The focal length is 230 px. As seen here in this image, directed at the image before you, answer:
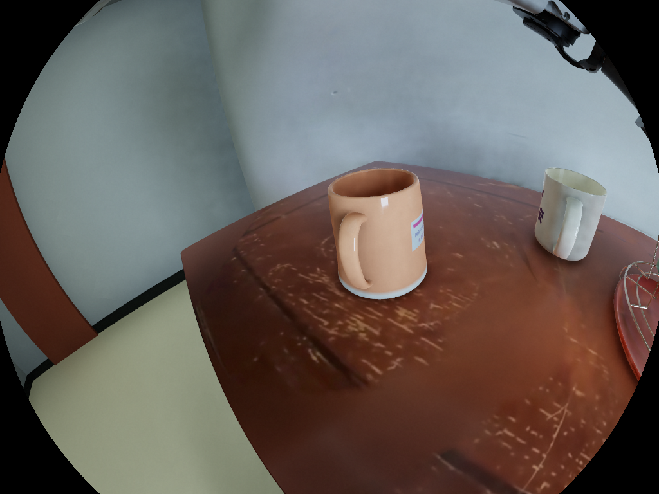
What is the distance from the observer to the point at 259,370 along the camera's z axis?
0.568 feet

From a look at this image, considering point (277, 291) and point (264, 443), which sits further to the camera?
point (277, 291)

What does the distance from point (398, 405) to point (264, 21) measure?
50.16 inches

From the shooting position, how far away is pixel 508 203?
1.015ft

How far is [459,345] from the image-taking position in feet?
0.50

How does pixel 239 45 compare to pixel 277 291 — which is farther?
pixel 239 45

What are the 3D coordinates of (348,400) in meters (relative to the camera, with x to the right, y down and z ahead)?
(0.013, 0.109, 0.140)

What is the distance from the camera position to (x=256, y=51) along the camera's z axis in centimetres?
82.4

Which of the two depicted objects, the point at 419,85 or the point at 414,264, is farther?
the point at 419,85

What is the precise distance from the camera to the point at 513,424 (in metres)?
0.09

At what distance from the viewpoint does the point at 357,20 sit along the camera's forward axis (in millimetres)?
416

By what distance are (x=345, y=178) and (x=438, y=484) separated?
0.26 meters

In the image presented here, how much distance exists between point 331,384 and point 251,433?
0.07 metres

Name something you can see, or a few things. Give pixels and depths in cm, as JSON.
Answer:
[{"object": "peach mug", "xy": [375, 199], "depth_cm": 16.7}, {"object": "white mug", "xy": [569, 224], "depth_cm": 13.5}]

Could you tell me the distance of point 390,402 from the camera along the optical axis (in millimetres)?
131

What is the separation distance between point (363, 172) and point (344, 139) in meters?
0.57

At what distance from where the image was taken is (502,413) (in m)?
0.10

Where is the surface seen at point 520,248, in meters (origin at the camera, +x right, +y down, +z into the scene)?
(0.235, 0.002, 0.219)
